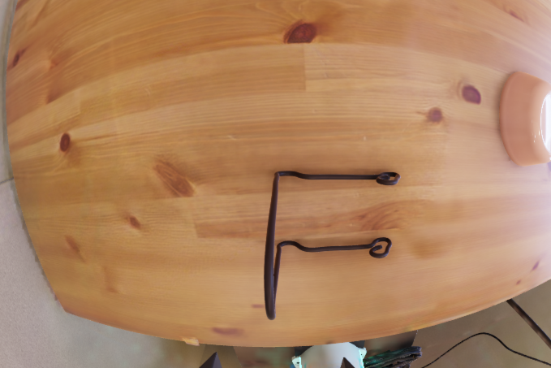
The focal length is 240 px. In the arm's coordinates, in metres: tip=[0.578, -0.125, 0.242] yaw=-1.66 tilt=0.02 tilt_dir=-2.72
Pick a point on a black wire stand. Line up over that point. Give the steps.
Black wire stand: pixel (268, 282)
Going straight down, the gripper lands at: (283, 221)
Gap right in the image: about -0.005 m
Gap up in the image: about 0.027 m (measured in the arm's xy plane; from this camera angle, the point appears below the landing spot)
Image right, in the arm's axes = (cos(yaw), sin(yaw)) = (cos(-1.66), sin(-1.66)) = (-0.089, -0.996)
Image up, in the arm's axes = (-sin(yaw), cos(yaw)) = (0.996, -0.089)
Move = gap right * image right + gap up * image up = -0.005 * (-0.089, -0.996) + 0.027 * (0.996, -0.089) = (0.027, 0.003) m
Goal = tip + move = (0.578, -0.125) + (0.027, 0.003) = (0.605, -0.122) m
Distance to move = sqrt(0.027^2 + 0.003^2) = 0.027 m
Lined up before moving (within 0.02 m)? 0.027 >= 0.02, so no
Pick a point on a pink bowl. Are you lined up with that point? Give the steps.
Pink bowl: pixel (522, 107)
Going straight down, the gripper lands at: (283, 221)
Gap right in the image: about 0.267 m
Gap up in the image: about 0.141 m
Image right, in the arm's axes = (cos(yaw), sin(yaw)) = (cos(-1.66), sin(-1.66)) = (-0.089, -0.996)
Image up, in the arm's axes = (-sin(yaw), cos(yaw)) = (0.996, -0.089)
Move = gap right * image right + gap up * image up = 0.267 * (-0.089, -0.996) + 0.141 * (0.996, -0.089) = (0.117, -0.278) m
Goal = tip + move = (0.578, -0.125) + (0.117, -0.278) = (0.695, -0.403) m
Distance to move = sqrt(0.117^2 + (-0.278)^2) = 0.302 m
Lined up (within 0.02 m)? 0.302 >= 0.02, so no
